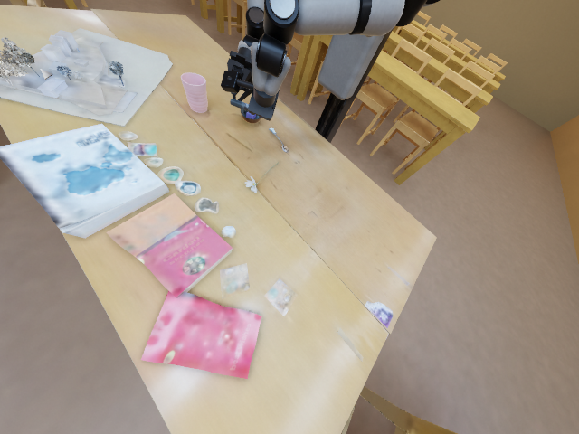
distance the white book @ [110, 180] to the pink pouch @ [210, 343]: 17.9 inches
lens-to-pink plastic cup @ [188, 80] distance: 25.0 inches
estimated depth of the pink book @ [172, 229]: 17.2 inches
